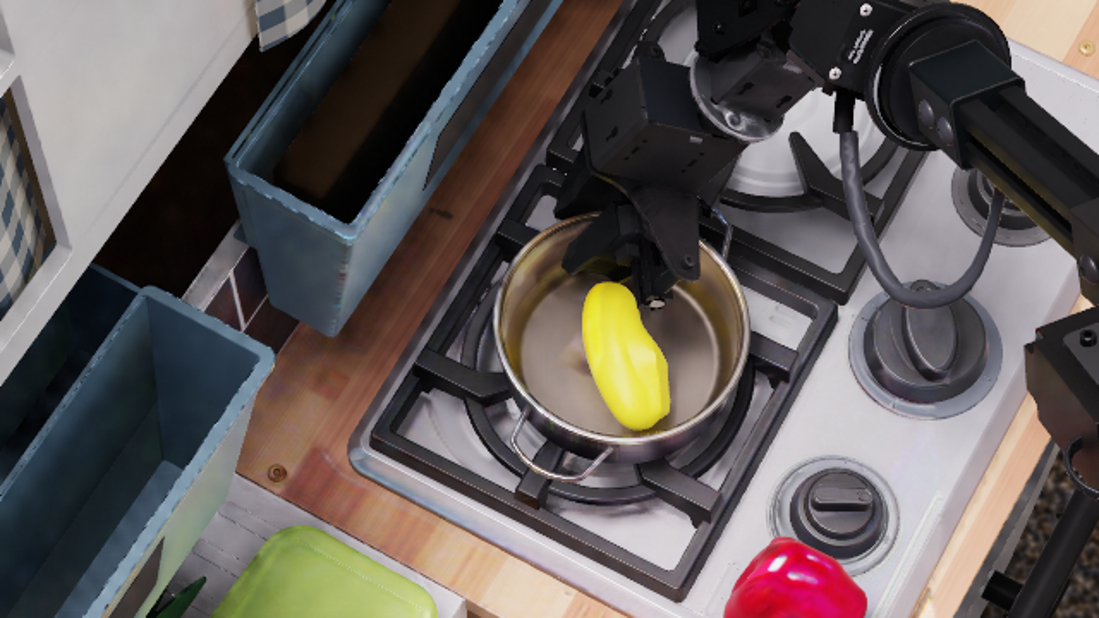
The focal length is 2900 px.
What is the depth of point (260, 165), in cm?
99.4
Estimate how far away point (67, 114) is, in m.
0.83
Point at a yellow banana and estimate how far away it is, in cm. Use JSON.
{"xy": [634, 387], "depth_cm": 106.8}
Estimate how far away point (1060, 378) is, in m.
0.74
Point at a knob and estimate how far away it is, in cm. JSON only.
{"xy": [926, 352], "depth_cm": 109.5}
